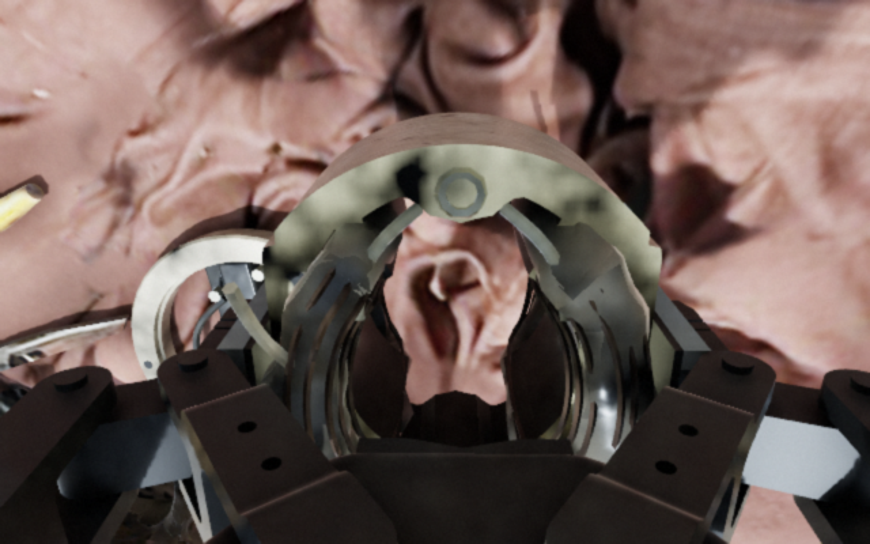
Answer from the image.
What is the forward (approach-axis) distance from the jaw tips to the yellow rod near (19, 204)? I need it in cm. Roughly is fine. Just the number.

8

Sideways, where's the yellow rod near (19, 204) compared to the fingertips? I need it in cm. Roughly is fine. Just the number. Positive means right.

-17

